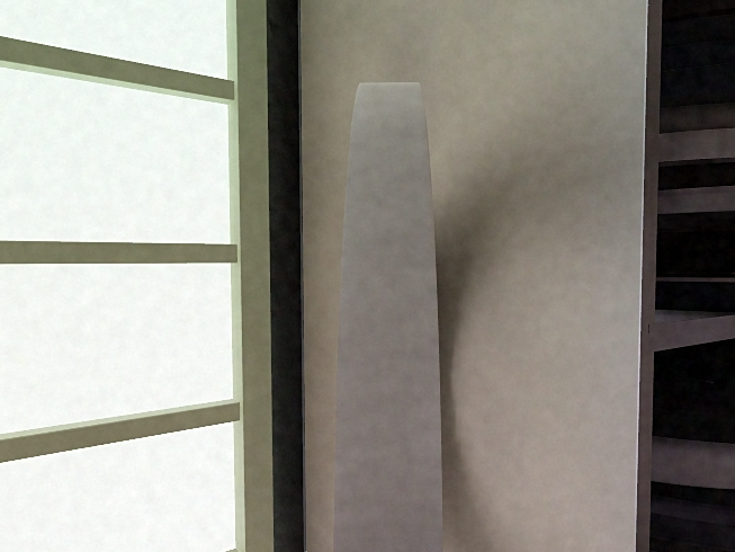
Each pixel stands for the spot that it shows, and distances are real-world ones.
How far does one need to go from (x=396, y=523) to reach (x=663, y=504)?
433mm

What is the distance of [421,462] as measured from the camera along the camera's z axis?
143 mm

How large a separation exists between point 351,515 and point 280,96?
0.697 meters

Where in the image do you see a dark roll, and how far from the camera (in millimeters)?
(691,531), 440 millimeters

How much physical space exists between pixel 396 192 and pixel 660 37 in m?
0.264

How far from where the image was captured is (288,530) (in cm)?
77.6

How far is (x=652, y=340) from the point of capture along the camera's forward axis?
34.5 centimetres

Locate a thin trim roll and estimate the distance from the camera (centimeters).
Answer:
(693, 144), 44.8 centimeters

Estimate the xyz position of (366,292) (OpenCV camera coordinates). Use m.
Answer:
(0.000, 0.005, 0.160)

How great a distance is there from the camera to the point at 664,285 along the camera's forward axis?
1.434 ft

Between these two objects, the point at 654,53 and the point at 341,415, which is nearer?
the point at 341,415

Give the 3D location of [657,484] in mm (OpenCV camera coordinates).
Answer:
(260, 187, 485)

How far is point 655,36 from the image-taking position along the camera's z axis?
338mm

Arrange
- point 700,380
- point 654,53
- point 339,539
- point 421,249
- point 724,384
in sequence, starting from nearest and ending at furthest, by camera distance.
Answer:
1. point 339,539
2. point 421,249
3. point 654,53
4. point 724,384
5. point 700,380

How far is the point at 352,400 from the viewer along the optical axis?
0.148 metres

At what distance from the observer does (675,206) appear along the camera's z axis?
0.461 m

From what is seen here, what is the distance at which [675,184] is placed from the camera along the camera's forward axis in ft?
1.567

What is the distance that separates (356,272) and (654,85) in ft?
0.907

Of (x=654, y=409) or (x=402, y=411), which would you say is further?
(x=654, y=409)
